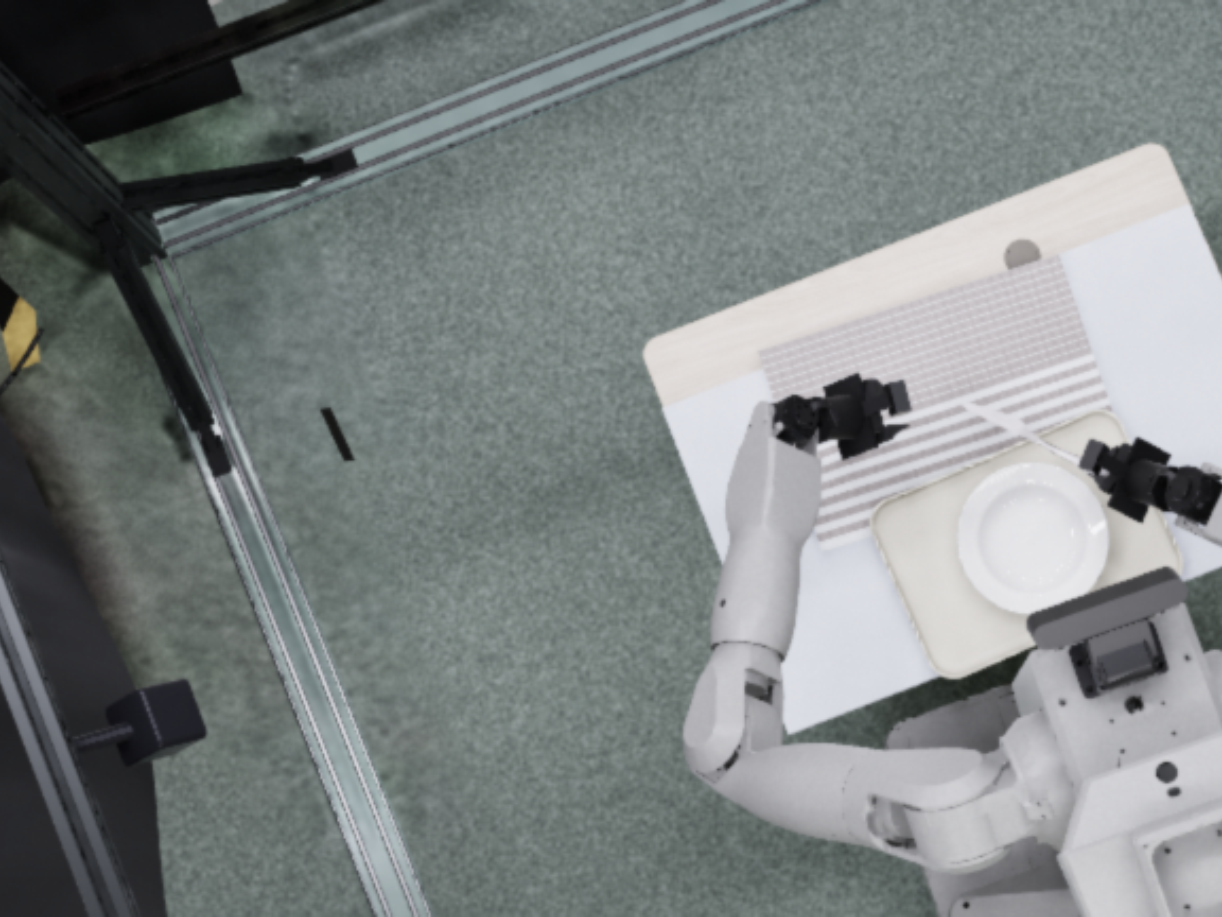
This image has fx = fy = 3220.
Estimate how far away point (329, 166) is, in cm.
526.3
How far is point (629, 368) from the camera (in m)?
5.237
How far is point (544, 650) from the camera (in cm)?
517.6
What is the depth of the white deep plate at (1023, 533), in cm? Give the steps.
Physical size: about 20.9 cm
Edge pixels: (961, 562), (1102, 509)
Size in the image = sqrt((1102 - 961)^2 + (562 - 509)^2) = 151 px
Depth = focal length * physical size / size in the image = 3220 * 20.9 / 151 = 445.7 cm
